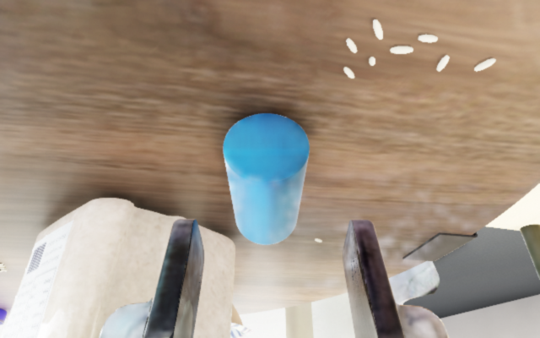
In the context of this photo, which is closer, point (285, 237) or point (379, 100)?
point (379, 100)

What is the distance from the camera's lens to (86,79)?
118 mm

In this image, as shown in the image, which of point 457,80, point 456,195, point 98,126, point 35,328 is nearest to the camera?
point 457,80

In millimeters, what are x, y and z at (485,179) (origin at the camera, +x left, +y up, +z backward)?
(-107, -5, -173)

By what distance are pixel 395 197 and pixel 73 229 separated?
171 millimetres

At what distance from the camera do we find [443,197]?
0.620 ft

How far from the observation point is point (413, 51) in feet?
0.353

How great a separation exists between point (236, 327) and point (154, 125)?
26.5 centimetres

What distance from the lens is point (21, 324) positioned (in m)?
0.176

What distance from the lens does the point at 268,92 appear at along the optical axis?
0.123 m

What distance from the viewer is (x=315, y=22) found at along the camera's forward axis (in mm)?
99

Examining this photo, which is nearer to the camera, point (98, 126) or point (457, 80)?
point (457, 80)

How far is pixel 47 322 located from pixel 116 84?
0.373 ft

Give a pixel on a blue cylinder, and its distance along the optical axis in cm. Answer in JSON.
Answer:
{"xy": [278, 179], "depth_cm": 11.5}

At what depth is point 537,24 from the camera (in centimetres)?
10.0

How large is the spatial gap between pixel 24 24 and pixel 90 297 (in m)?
0.115

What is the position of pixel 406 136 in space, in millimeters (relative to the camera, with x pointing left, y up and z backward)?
(-56, 13, -144)

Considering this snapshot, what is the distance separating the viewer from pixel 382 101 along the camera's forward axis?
127 mm
